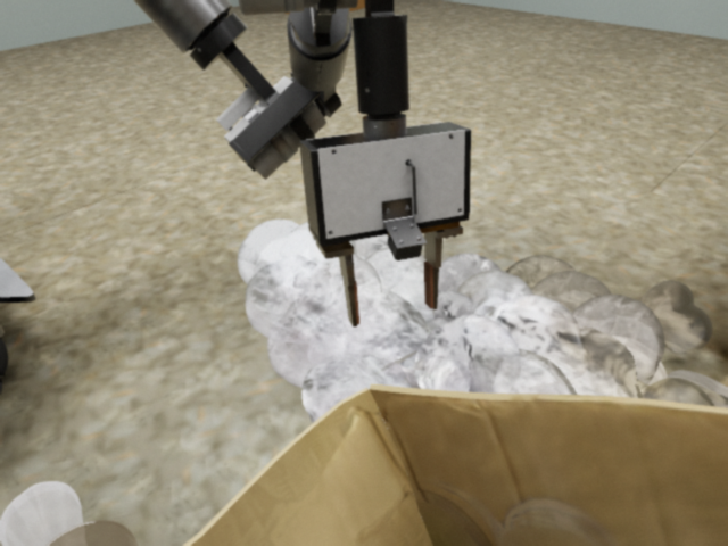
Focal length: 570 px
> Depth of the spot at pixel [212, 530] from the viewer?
roughly 43.2cm
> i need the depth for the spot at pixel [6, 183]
roughly 138.4cm
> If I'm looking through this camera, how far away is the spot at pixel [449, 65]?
roughly 214.9cm
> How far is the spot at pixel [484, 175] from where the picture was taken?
roughly 136.9cm
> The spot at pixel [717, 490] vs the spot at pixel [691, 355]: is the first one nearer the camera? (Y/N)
Y
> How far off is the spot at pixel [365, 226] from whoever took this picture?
roughly 49.0cm
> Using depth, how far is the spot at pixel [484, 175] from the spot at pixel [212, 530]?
roughly 110.8cm
